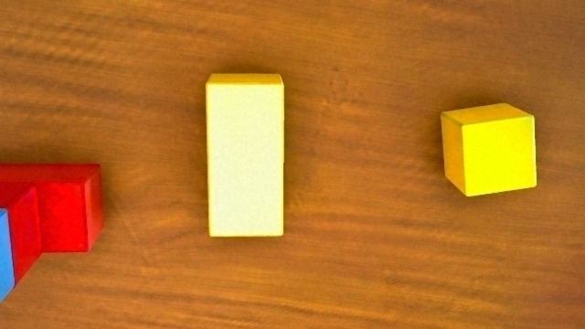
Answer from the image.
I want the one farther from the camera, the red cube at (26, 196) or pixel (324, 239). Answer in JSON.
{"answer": "pixel (324, 239)"}

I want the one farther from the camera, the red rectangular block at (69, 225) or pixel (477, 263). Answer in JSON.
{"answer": "pixel (477, 263)"}

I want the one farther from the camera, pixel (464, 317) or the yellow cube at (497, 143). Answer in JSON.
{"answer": "pixel (464, 317)"}

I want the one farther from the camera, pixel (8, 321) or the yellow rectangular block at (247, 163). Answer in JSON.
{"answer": "pixel (8, 321)"}

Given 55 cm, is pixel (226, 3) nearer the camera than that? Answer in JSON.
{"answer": true}

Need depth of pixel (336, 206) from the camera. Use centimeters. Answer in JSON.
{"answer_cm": 28.5}

